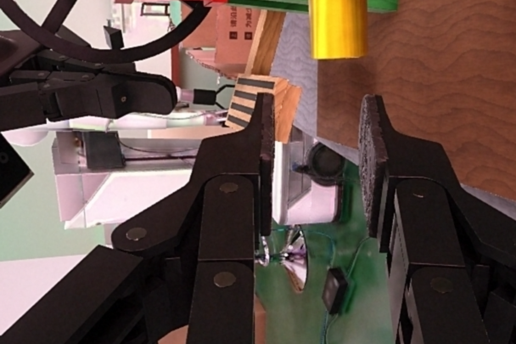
| side shift to align with the flywheel at (8, 2) | 13.5 cm to the left |
| point (489, 200) lateral side relative to the gripper | Right |
| end effector to the flywheel at (8, 2) axial | 11.0 cm |
